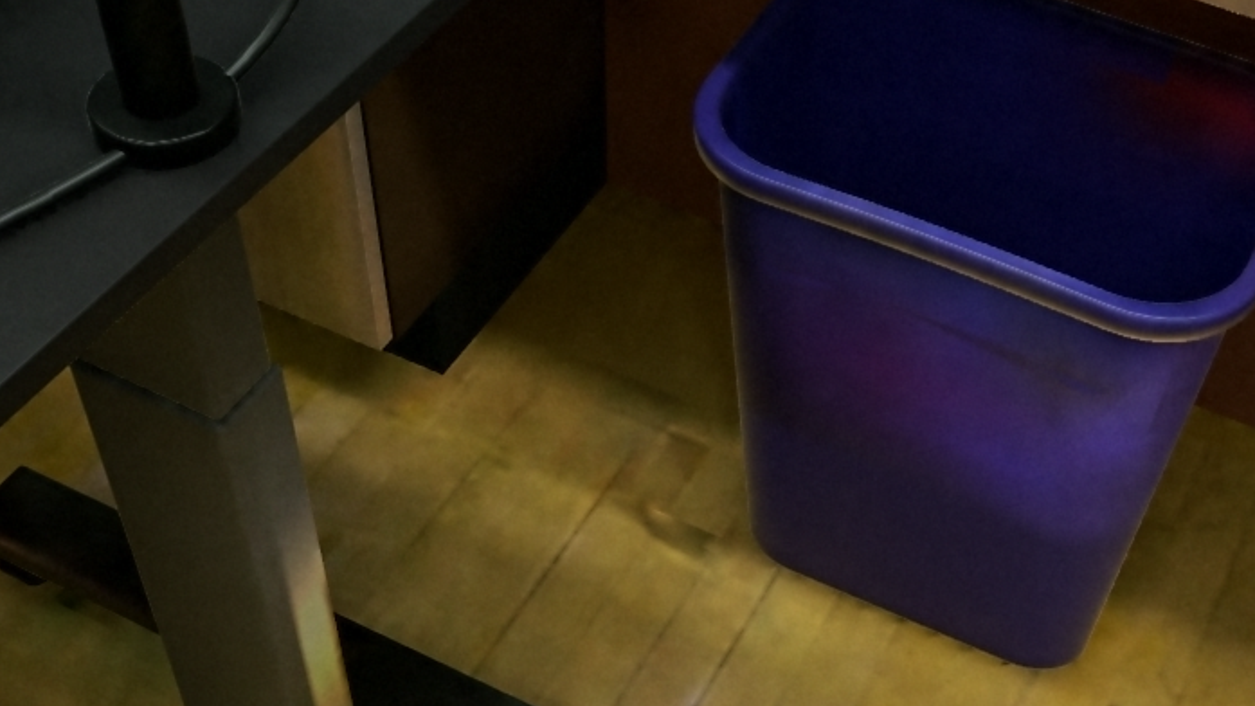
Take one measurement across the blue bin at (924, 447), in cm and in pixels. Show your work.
Physical span: about 33.9 cm
Edge pixels: (720, 189), (1198, 391)
Span in the image = sqrt((1198 - 720)^2 + (391 - 189)^2) = 519 px
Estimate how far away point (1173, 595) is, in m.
1.591
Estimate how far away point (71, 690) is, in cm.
145.0
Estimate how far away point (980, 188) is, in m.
1.423
